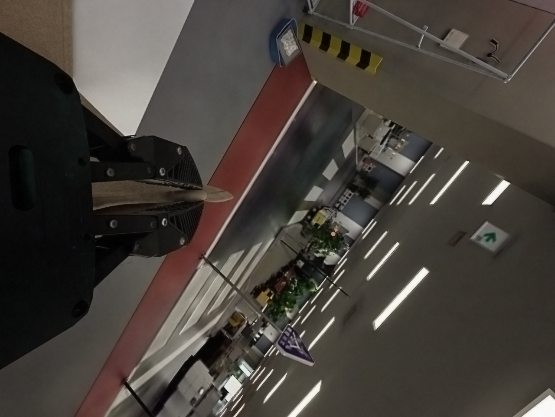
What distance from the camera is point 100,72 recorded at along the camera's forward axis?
1.344 feet

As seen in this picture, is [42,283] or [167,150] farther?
[167,150]

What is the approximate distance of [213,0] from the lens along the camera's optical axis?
4.114ft

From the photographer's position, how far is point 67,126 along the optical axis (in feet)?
0.22

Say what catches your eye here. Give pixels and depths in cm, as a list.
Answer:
- rack (421, 31): 134.8 cm
- blue bin (276, 35): 169.9 cm

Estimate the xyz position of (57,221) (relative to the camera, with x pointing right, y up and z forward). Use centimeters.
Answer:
(-6.3, -0.4, 6.3)

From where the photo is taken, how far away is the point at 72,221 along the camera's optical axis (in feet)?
0.22

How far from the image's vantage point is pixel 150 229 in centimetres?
12.2

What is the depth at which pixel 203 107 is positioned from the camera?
64.66 inches

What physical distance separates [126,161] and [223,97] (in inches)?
73.40

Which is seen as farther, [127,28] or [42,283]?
[127,28]

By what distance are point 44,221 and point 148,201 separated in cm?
11.5

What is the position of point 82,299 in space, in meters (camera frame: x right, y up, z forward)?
(-0.064, -0.030, 0.072)

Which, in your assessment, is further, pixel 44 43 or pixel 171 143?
pixel 44 43

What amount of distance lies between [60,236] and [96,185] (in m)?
0.17

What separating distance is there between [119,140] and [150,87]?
1.640ft

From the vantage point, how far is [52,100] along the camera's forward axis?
2.46 inches

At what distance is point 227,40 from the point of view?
1.47 meters
